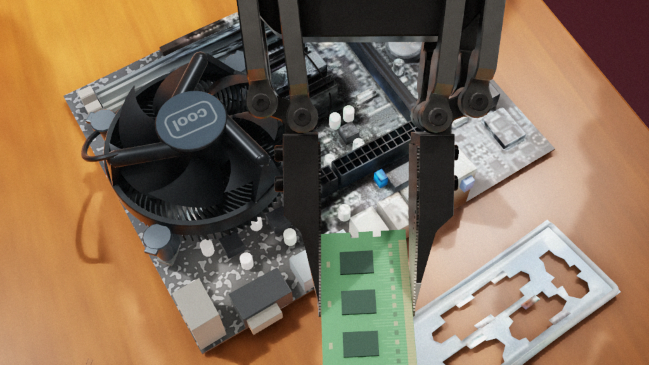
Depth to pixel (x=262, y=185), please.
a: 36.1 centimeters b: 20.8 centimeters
a
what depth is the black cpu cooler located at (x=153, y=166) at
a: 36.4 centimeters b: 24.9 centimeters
a
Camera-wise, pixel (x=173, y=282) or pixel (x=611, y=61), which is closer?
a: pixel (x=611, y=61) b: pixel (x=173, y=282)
b
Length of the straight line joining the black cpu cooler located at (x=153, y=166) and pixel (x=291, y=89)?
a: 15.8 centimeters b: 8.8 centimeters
a
